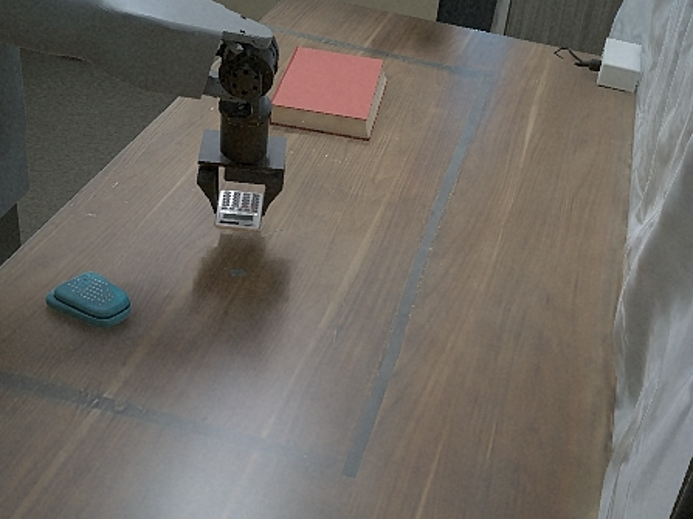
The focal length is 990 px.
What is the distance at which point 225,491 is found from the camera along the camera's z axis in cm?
95.0

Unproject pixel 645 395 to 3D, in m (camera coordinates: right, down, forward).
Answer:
(0.294, 0.134, 0.956)

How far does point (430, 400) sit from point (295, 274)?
26.7cm

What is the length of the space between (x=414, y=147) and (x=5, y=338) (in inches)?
28.19

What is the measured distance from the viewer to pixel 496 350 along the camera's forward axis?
3.814ft

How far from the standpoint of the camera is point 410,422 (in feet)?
3.45

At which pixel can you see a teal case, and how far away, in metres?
(106, 307), 1.123 metres

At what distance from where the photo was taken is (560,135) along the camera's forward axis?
1651 millimetres

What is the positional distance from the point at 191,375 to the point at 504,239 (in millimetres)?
507

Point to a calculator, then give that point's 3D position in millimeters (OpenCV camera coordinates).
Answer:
[231,217], at (-144, -53, 1248)

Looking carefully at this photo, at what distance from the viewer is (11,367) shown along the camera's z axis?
106.3 centimetres

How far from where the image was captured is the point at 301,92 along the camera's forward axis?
1.60 meters

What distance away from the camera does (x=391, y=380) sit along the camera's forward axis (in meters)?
1.10

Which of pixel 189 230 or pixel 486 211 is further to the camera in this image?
pixel 486 211

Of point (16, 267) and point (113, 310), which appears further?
point (16, 267)

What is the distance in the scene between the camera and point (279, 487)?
0.96 m

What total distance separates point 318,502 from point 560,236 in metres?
0.61

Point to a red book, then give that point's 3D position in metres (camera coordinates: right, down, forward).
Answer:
(326, 89), at (-0.033, -0.279, 1.618)

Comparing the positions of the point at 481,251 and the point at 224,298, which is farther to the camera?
the point at 481,251

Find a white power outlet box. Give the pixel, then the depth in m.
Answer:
(625, 73), 1.809 m

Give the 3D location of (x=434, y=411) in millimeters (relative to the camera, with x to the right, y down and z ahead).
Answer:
(96, 165, 1067)
